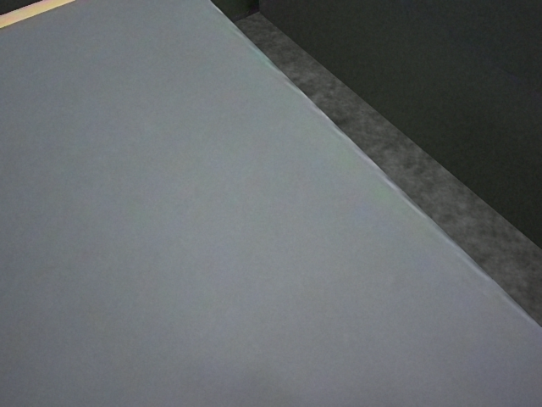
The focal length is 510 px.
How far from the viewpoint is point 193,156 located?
0.35m

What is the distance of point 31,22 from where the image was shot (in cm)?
44.2

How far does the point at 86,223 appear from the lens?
0.32m

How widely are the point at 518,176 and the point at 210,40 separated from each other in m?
0.93

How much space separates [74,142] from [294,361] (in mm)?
217

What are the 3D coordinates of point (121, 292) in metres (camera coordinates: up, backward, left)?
(-0.051, -0.288, 0.085)

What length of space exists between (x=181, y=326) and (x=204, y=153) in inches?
4.94

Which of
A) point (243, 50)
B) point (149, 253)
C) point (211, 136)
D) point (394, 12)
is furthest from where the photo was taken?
point (394, 12)

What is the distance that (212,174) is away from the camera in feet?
1.11

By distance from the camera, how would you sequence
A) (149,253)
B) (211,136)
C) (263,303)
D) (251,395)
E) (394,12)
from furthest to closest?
1. (394,12)
2. (211,136)
3. (149,253)
4. (263,303)
5. (251,395)

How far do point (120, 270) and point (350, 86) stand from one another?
4.281 feet

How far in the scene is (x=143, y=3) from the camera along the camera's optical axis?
0.45 metres

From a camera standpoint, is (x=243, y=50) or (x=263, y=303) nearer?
(x=263, y=303)

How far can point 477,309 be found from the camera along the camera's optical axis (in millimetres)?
277

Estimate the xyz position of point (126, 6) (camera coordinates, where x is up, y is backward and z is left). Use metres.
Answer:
(0.176, -0.453, 0.129)

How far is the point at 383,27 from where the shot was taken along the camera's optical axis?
125.5 cm

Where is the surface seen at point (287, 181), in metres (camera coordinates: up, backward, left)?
(0.014, -0.332, -0.011)

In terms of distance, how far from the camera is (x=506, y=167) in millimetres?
1139

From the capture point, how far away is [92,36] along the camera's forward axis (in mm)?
428

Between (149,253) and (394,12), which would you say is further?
(394,12)

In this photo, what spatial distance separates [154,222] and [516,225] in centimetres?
110.5

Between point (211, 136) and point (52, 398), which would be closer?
point (52, 398)

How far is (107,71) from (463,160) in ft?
3.41
